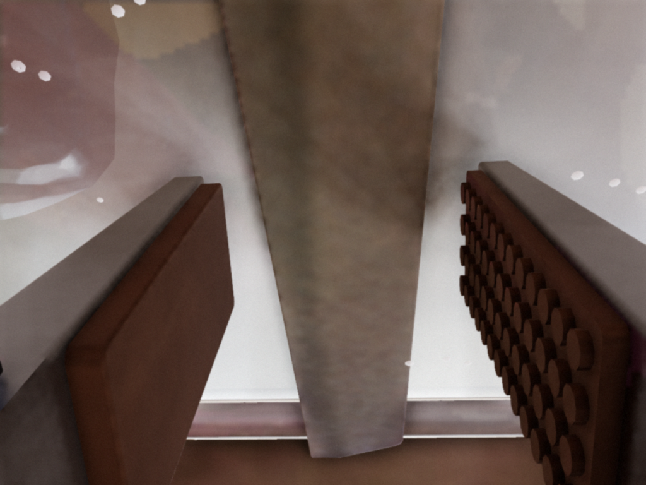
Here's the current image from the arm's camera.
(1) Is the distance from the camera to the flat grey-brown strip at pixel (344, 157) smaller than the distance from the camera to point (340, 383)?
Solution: Yes.
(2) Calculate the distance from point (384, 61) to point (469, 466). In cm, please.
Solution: Looks like 12.1 cm.
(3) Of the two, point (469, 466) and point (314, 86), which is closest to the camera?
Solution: Point (314, 86) is the nearer one.
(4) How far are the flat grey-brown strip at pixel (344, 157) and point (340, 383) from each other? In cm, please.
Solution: approx 6.4 cm
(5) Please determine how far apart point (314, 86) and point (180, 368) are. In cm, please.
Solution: Approximately 4.2 cm.
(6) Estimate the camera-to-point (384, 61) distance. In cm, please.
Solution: 8.7 cm from the camera.
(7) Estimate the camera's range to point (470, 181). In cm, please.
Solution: Maybe 9.5 cm.
